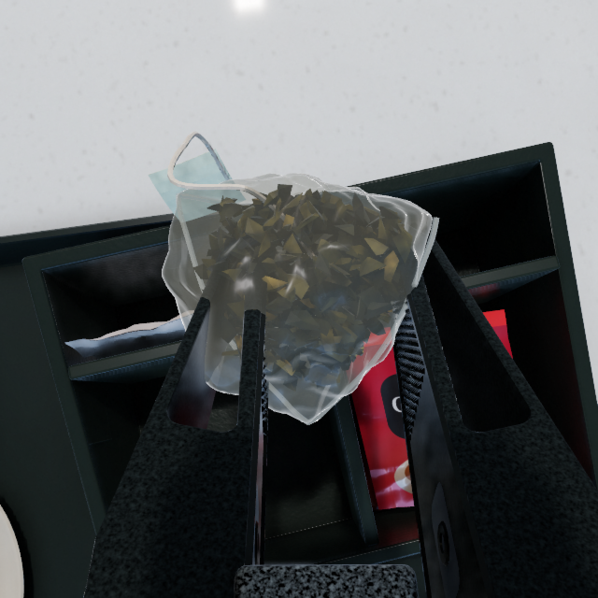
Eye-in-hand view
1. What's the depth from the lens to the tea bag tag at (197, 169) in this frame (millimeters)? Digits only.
168
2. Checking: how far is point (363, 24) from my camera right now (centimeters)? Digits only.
30.1
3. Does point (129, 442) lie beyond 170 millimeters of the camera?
Yes
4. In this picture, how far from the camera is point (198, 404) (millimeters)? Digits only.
99
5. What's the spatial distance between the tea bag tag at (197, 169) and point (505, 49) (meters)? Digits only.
0.198
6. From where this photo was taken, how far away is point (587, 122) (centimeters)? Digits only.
29.6
